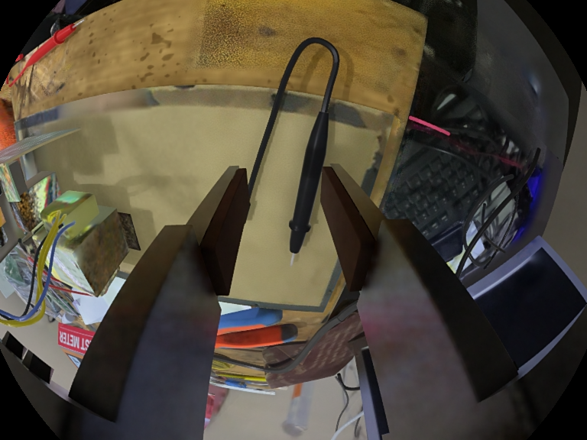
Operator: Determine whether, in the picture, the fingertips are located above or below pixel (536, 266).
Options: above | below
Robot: above
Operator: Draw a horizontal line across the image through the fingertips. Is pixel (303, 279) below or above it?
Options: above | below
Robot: below
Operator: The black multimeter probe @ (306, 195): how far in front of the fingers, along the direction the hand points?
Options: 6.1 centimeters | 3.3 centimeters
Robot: 3.3 centimeters
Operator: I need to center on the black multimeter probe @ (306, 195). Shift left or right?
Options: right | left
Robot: right
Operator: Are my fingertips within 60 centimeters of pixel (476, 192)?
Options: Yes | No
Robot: Yes
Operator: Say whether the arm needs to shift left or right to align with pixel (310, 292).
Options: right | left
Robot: right
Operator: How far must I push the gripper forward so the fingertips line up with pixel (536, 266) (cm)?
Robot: 2.8 centimeters
